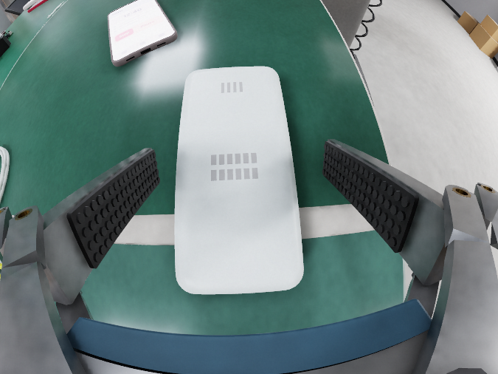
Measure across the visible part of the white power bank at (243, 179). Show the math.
True size ≈ 6.6 cm
Edge pixels: (175, 184), (295, 176)
Apparent size = sqrt((295 - 175)^2 + (184 - 176)^2) = 120 px
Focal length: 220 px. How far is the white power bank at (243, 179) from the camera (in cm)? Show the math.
Distance from the camera = focal length * true size / apparent size = 220 * 6.6 / 120 = 12.1 cm
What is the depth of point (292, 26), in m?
0.199
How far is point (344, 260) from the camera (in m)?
0.133
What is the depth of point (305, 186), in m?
0.147
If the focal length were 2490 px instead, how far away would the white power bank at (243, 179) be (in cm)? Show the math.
Distance from the camera = focal length * true size / apparent size = 2490 * 6.6 / 120 = 136.9 cm
